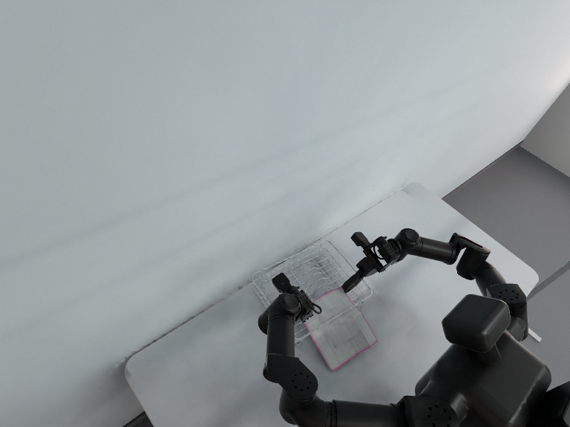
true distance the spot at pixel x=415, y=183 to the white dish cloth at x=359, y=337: 1.14 meters
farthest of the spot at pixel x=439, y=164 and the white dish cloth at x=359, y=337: the spot at pixel x=439, y=164
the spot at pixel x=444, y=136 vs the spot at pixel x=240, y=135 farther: the spot at pixel x=444, y=136
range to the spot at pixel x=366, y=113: 1.25 meters
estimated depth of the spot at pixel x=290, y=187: 1.24 meters
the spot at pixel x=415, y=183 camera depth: 2.21 meters
